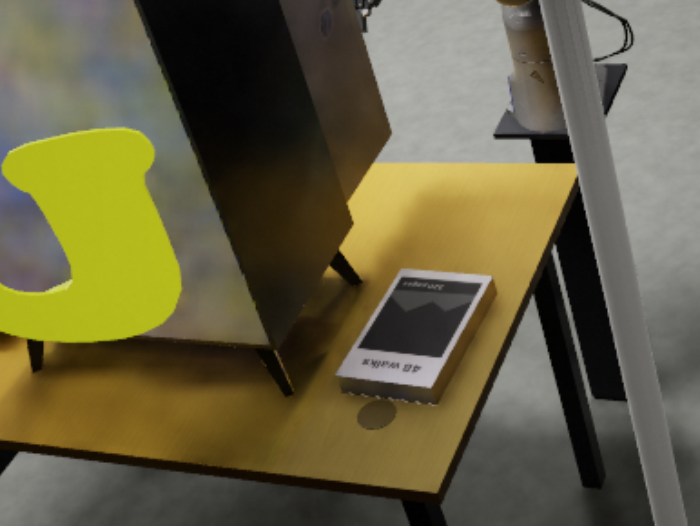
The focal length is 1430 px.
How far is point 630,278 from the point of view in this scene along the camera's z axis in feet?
3.344

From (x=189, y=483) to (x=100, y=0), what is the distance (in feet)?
5.440

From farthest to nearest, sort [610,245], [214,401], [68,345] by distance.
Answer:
[68,345]
[214,401]
[610,245]

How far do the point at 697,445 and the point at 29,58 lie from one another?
5.432 ft

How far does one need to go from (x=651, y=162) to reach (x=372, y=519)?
1324 millimetres

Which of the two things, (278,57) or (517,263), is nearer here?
(278,57)

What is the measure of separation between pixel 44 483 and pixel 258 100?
1.631 meters

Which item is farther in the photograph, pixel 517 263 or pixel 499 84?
pixel 499 84

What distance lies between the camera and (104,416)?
2347 millimetres

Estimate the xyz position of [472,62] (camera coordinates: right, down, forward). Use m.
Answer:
(0.383, -0.626, 4.440)

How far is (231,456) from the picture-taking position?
7.178ft

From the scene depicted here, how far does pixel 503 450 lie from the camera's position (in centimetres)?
309.0

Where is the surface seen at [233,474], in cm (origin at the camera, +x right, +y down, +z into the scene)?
(-17.8, 32.0, 217.6)

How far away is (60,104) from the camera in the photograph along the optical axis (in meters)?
2.005

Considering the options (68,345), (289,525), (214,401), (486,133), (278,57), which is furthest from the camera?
(486,133)

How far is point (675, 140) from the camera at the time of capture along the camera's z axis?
3818 millimetres

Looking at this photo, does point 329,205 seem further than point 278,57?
Yes

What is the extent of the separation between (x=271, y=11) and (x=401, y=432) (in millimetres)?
656

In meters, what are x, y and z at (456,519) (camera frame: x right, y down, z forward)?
(0.219, 0.529, 2.972)

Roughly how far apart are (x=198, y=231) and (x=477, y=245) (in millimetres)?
575

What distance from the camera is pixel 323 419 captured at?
219.6 centimetres

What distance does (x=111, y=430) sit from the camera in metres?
2.313

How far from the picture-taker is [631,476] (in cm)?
293.7
